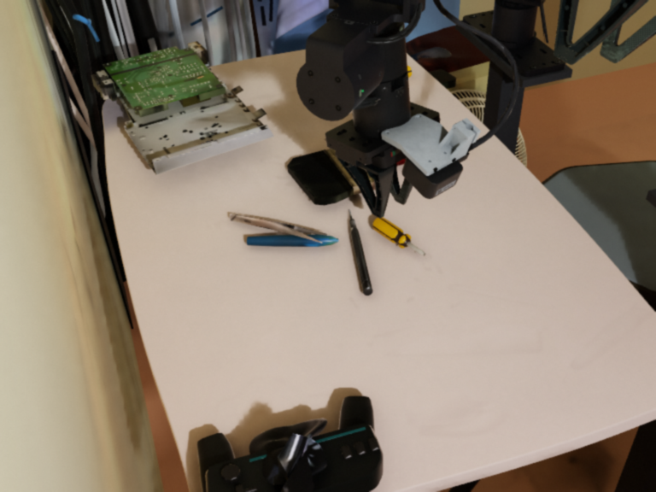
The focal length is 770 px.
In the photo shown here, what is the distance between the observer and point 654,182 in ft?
4.108

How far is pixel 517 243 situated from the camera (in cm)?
83.3

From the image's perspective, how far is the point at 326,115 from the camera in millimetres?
667

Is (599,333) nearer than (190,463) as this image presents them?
No

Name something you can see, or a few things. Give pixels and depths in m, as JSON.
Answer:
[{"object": "metal tweezers", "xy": [291, 230], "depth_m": 0.835}, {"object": "yellow screwdriver", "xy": [391, 236], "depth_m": 0.831}, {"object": "green circuit board", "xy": [183, 74], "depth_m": 1.042}, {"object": "metal chassis", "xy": [196, 124], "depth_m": 0.989}]

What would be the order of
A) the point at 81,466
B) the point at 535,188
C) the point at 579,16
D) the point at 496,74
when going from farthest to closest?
the point at 579,16 > the point at 496,74 > the point at 535,188 > the point at 81,466

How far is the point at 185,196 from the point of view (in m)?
0.919

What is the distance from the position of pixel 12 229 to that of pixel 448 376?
411 millimetres

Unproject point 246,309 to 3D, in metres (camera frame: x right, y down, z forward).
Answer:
(-0.082, 0.064, 0.771)

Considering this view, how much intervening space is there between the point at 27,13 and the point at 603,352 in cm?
78.2

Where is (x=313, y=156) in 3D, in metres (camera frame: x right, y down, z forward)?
(-0.019, -0.111, 0.958)

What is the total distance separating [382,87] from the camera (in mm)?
713

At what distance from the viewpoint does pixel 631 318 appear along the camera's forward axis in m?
0.743

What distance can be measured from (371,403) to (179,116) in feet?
1.698

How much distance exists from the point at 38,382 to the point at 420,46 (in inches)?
59.95

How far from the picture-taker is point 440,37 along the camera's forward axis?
1.805 meters

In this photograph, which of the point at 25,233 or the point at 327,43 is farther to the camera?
the point at 327,43

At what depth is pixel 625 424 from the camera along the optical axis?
2.152 ft
